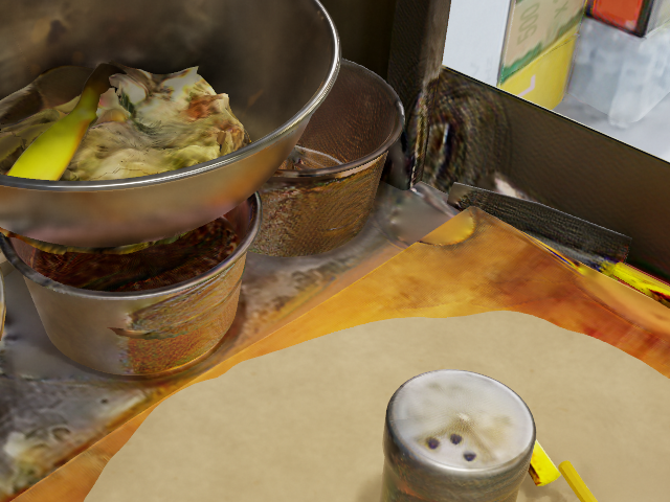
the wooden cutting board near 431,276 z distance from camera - 71.9 centimeters.
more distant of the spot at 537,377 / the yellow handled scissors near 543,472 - The spot at 537,377.
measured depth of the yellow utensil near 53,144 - 62.7 centimeters.
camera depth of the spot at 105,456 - 58.3 centimeters.
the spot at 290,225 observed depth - 72.5 centimeters.
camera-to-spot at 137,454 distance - 58.3 centimeters.
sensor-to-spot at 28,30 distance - 72.3 centimeters.
